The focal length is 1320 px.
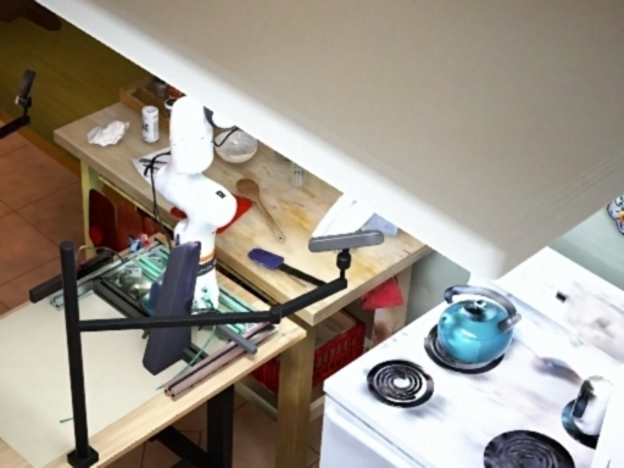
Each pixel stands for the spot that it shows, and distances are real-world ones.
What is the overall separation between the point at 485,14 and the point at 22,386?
203.4 cm

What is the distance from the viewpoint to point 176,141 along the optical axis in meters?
3.331

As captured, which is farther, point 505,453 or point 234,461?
point 234,461

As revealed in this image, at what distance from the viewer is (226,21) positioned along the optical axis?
1712 mm

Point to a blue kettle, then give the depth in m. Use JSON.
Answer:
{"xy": [458, 345], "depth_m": 3.461}

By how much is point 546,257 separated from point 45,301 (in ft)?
4.536

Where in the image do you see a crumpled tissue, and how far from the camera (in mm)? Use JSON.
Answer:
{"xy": [102, 134], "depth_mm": 4221}

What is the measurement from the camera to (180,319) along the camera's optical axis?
2972 millimetres

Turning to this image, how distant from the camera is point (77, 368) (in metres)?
3.009

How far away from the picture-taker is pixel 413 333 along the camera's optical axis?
11.793ft

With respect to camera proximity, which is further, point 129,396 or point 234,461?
point 234,461

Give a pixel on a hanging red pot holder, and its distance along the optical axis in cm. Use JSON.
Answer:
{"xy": [388, 299], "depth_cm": 386.9}

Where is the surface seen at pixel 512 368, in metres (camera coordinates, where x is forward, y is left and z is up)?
(3.504, -0.532, -0.357)

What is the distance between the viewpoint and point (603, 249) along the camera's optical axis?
350.3 centimetres

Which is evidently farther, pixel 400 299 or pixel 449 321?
pixel 400 299

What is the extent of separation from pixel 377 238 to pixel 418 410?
1.866 ft

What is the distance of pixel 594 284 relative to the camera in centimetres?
342.0

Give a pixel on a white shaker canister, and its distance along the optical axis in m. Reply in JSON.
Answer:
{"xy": [149, 118], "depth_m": 4.195}

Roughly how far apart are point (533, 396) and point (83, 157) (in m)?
1.659

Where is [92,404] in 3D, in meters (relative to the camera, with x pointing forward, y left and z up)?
(3.378, 0.562, -0.435)

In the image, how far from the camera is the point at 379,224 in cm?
392.2
